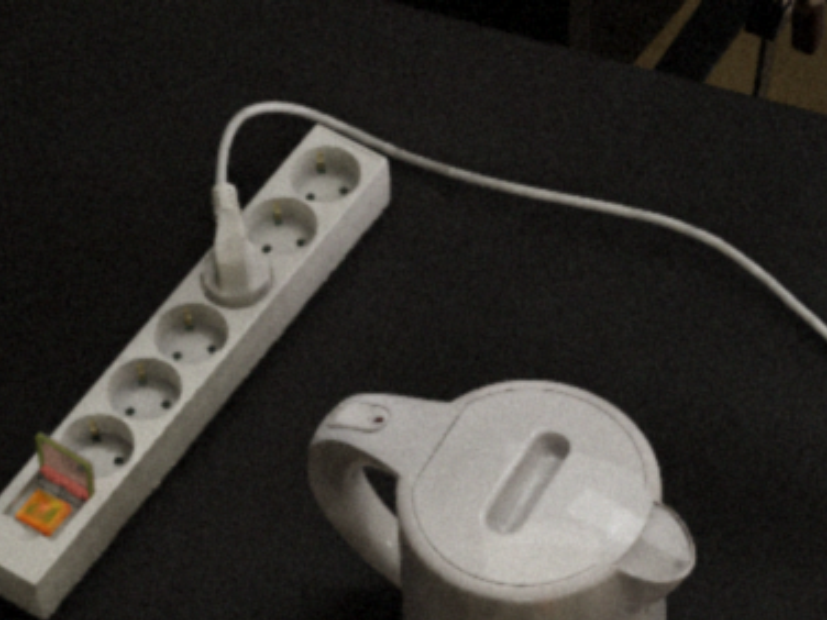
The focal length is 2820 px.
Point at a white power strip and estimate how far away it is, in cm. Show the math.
Pixel: (124, 447)
Edges: (121, 352), (208, 423)
Size in pixels = √((208 - 121)² + (423 - 352)²) = 112 px
Actual size ≈ 6.1 cm
Depth = focal length × actual size / size in pixels = 2820 × 6.1 / 112 = 153.6 cm
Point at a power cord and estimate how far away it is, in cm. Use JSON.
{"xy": [223, 148], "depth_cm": 153.6}
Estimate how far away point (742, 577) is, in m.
1.47
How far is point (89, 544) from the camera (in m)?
1.45
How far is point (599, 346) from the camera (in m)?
1.54
